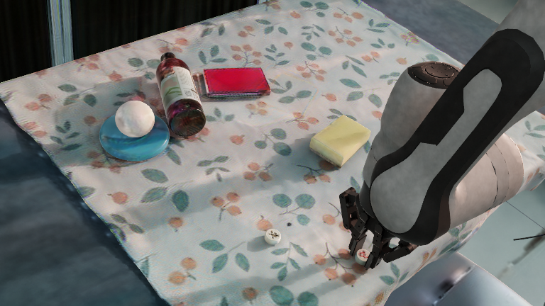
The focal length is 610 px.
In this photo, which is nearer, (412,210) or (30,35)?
(412,210)

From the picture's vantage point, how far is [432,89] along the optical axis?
65.6 cm

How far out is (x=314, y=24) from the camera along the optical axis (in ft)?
4.59

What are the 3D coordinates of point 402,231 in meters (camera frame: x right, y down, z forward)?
(0.132, 0.081, 0.619)

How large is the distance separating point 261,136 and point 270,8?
0.44 m

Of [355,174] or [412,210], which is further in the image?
[355,174]

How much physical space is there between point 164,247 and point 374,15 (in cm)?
84.8

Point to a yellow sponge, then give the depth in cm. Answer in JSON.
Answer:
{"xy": [336, 137], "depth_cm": 107.2}

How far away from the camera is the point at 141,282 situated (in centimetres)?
83.4

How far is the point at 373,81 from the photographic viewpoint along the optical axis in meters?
1.27

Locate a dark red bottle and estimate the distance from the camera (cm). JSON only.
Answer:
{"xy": [169, 78], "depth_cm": 107.4}

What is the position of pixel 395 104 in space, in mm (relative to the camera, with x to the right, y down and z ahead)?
(141, -56, 696)

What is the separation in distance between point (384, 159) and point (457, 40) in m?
0.93

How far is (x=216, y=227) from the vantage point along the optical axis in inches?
36.41

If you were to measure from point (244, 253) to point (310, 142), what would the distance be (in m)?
0.27

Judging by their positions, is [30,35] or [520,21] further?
[30,35]

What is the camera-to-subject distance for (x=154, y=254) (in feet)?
2.85

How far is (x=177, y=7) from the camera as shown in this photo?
145.4cm

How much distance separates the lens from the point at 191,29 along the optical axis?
1299 mm

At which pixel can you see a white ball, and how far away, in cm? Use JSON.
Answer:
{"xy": [131, 114], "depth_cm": 98.0}
